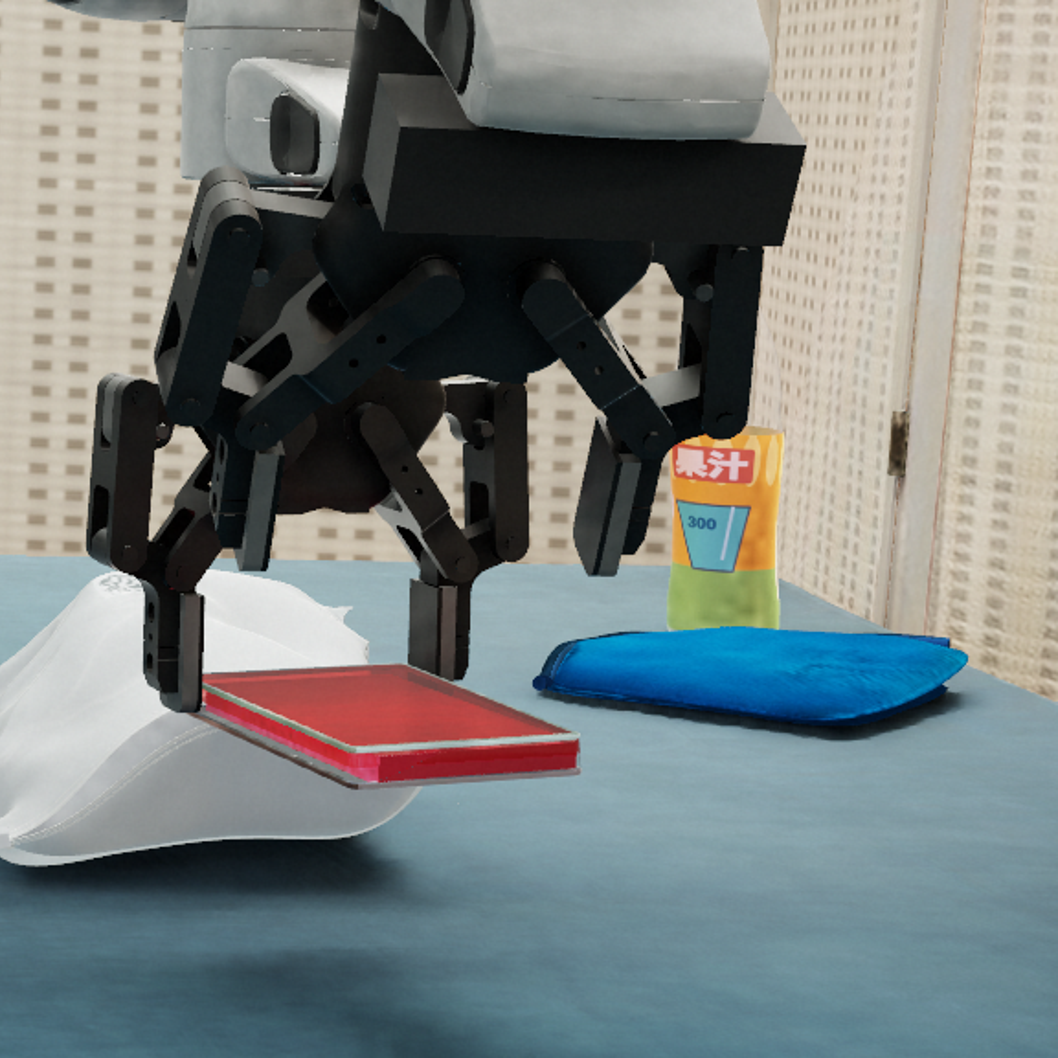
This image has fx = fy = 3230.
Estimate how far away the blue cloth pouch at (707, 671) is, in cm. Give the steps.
Real size ~ 18.6 cm
Opposite edges: (543, 664), (942, 683)
Size in pixels = sqrt((942 - 543)**2 + (683 - 664)**2) = 399 px
Depth = focal length * real size / size in pixels = 3230 * 18.6 / 399 = 150.6 cm
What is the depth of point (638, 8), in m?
0.675
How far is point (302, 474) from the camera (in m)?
1.007
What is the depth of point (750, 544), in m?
1.669
